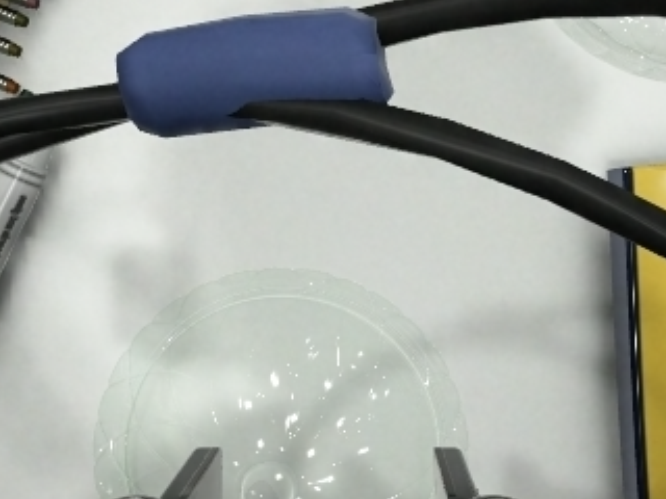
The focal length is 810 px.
* **the point at (344, 34) vs the point at (38, 296) nearer:** the point at (344, 34)
* **the point at (558, 244) camera depth:** 273 mm
* **depth of the point at (306, 177):** 276 mm
* **range the point at (367, 190) to the point at (306, 177):** 21 mm
* **depth reading for the point at (386, 263):** 276 mm
* **the point at (259, 3) observed depth:** 276 mm
* **the point at (367, 190) distance from viewpoint:** 276 mm
